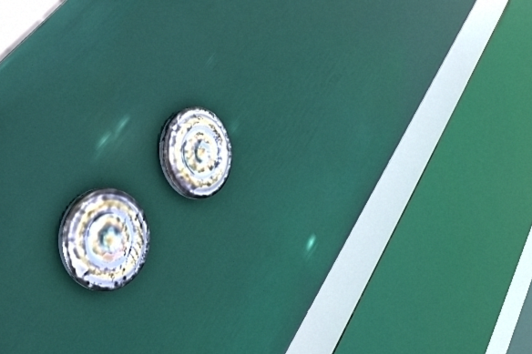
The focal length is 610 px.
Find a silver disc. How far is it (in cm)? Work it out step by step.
Position in the image: (117, 223)
Edge pixels: (104, 187), (104, 290)
Size in pixels = 290 - 187 = 103 px
Physical size ≈ 4.7 cm
Depth = focal length × physical size / size in pixels = 610 × 4.7 / 103 = 27.8 cm
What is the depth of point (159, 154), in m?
0.303
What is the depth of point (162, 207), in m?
0.308
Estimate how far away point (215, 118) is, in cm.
32.2
